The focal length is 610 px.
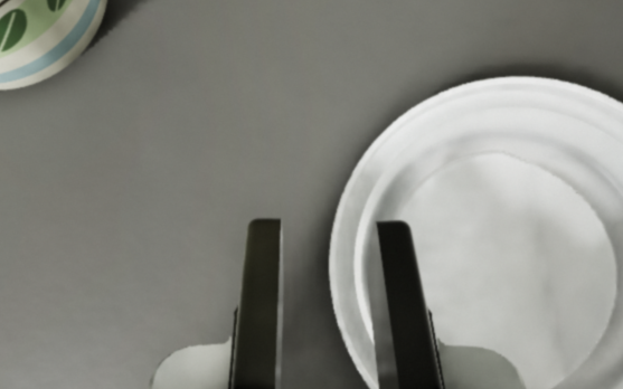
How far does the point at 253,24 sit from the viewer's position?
17.3 centimetres

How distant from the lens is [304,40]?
17.2cm

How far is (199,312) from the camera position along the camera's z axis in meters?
0.157

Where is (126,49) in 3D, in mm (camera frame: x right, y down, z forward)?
(-53, -41, 172)

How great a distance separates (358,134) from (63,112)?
0.083 metres

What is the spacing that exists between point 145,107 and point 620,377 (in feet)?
0.466

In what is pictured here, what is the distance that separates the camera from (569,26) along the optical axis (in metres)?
0.172

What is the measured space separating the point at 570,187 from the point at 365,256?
2.17 inches

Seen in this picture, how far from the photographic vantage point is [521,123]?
0.161 m

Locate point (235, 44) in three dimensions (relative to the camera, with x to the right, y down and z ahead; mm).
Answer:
(-22, -43, 172)

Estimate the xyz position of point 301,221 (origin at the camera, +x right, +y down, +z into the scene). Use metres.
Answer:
(-0.003, 0.007, 0.161)

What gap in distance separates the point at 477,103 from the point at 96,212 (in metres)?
0.104

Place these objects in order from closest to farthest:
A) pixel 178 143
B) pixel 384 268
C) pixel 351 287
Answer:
1. pixel 384 268
2. pixel 351 287
3. pixel 178 143

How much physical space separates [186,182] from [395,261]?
77 mm

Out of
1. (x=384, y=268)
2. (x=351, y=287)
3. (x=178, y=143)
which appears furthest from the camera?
(x=178, y=143)

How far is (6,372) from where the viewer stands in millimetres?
155

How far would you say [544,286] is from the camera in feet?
0.508

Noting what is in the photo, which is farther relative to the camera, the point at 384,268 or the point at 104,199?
the point at 104,199

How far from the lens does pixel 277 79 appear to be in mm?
169

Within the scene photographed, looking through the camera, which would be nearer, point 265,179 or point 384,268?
point 384,268

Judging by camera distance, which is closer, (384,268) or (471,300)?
(384,268)

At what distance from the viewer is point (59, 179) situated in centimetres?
16.4

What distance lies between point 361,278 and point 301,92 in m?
0.054
